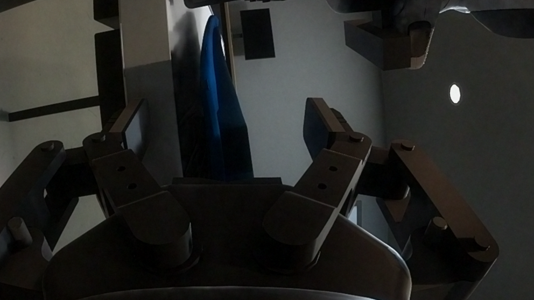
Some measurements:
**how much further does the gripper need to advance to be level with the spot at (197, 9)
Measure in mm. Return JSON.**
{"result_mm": 221}

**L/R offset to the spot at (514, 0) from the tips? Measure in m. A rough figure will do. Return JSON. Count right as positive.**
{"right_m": 0.19}

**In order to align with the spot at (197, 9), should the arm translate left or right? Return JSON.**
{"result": "left"}

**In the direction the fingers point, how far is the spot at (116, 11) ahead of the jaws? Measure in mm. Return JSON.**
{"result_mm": 92}

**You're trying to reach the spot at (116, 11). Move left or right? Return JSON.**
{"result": "left"}

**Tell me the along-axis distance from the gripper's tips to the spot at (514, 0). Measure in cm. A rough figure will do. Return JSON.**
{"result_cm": 2}

